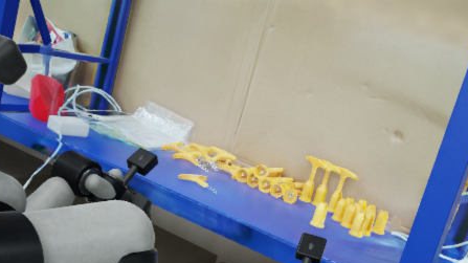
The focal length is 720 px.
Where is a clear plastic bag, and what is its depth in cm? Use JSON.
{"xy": [154, 128], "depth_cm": 204.1}
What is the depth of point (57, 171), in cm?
115.1
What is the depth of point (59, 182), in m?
1.14
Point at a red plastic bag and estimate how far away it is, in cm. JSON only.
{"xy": [51, 102], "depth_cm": 184.0}
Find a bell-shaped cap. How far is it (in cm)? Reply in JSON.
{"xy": [321, 210], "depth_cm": 162.6}
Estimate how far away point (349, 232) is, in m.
1.66
